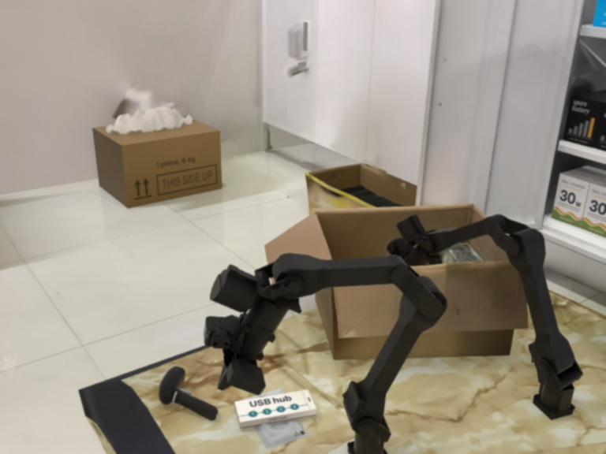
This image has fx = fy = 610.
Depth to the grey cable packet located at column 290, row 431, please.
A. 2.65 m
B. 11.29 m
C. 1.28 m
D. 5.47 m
C.
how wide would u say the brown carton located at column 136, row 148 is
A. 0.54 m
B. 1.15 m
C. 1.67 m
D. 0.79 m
A.
